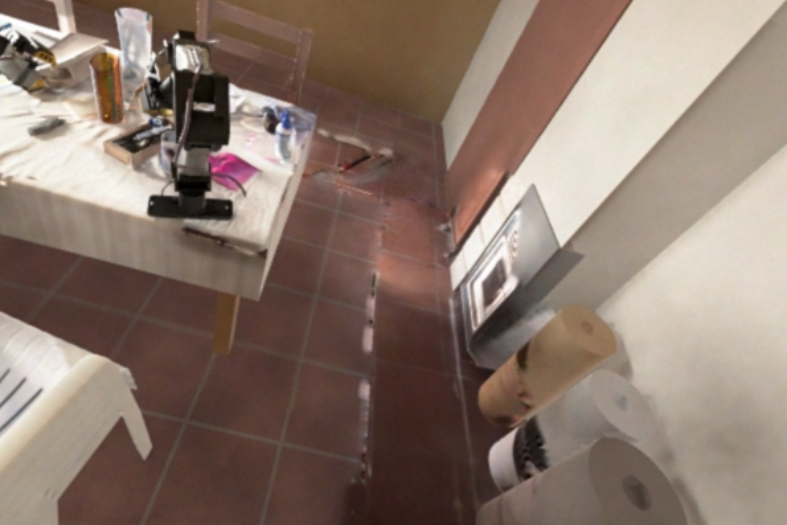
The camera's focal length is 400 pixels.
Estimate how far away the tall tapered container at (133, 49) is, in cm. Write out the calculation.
True size ≈ 21.6 cm
Edge pixels: (133, 9), (133, 76)
Apparent size = 76 - 9 = 67 px
Distance from the camera = focal length × true size / apparent size = 400 × 21.6 / 67 = 129.0 cm
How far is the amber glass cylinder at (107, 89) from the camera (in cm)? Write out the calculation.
True size ≈ 19.3 cm
Edge pixels: (103, 53), (112, 123)
Apparent size = √((112 - 103)² + (123 - 53)²) = 71 px
Distance from the camera = focal length × true size / apparent size = 400 × 19.3 / 71 = 108.7 cm
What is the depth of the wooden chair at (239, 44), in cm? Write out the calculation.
True size ≈ 48.3 cm
Edge pixels: (197, 30), (305, 68)
Apparent size = √((305 - 197)² + (68 - 30)²) = 114 px
Distance from the camera = focal length × true size / apparent size = 400 × 48.3 / 114 = 169.5 cm
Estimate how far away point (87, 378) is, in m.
0.721
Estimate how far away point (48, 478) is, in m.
0.712
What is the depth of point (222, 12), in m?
1.666
